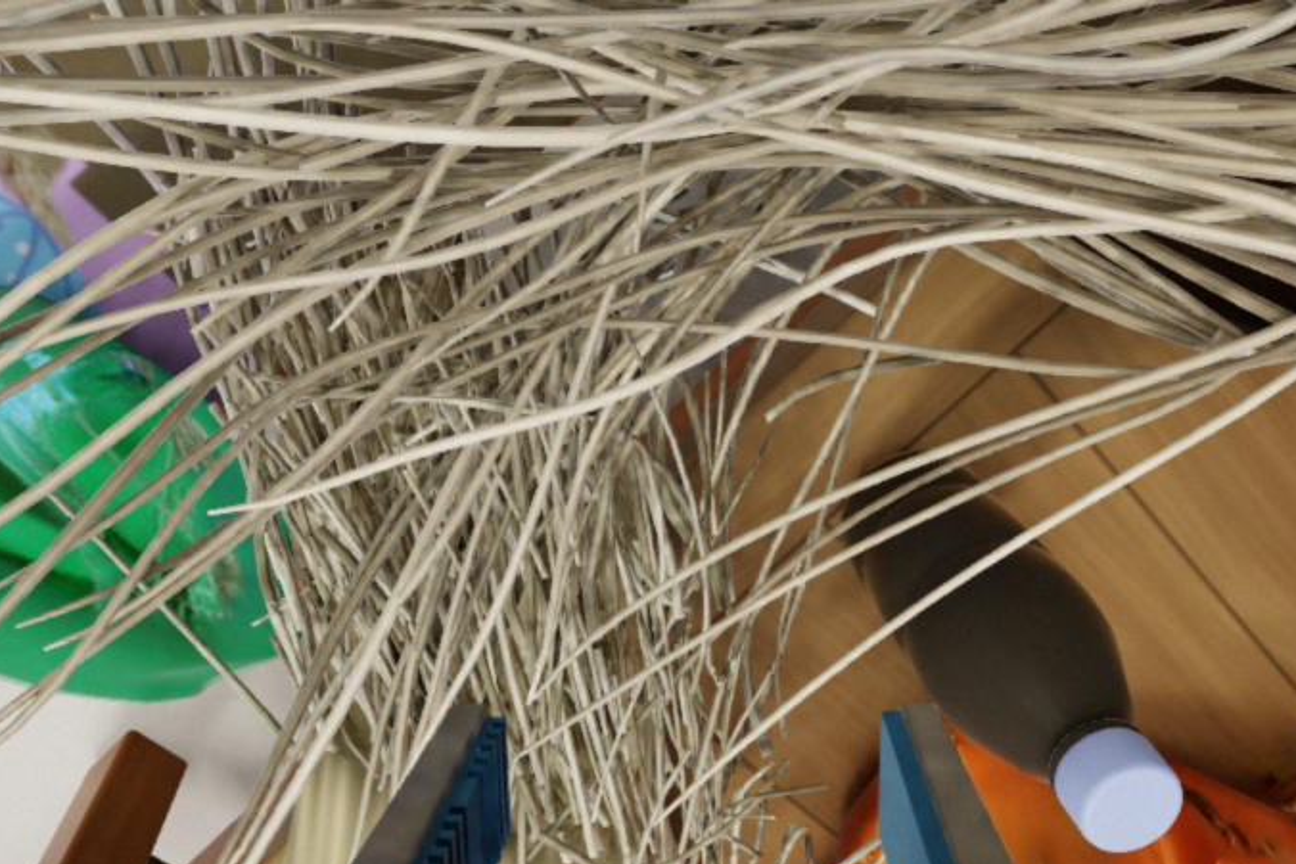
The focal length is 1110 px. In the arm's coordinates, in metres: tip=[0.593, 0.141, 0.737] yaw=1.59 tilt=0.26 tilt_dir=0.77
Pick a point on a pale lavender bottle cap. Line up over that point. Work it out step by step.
Pale lavender bottle cap: pixel (1116, 813)
Where the gripper would land: (548, 158)
Gap right in the picture: about 0.139 m
Gap up in the picture: about -0.107 m
Picture right, in the arm's axes = (cos(yaw), sin(yaw)) = (cos(1.59), sin(1.59)) = (-0.019, 1.000)
Picture up, in the arm's axes = (-sin(yaw), cos(yaw)) = (-1.000, -0.019)
Move = gap right * picture right + gap up * picture up = 0.139 * (-0.019, 1.000) + (-0.107) * (-1.000, -0.019) = (0.104, 0.141) m
New position = tip + move = (0.593, 0.141) + (0.104, 0.141) = (0.697, 0.282) m
Length of the move = sqrt(0.104^2 + 0.141^2) = 0.175 m
Lined up before moving (within 0.02 m)? 0.175 >= 0.02, so no
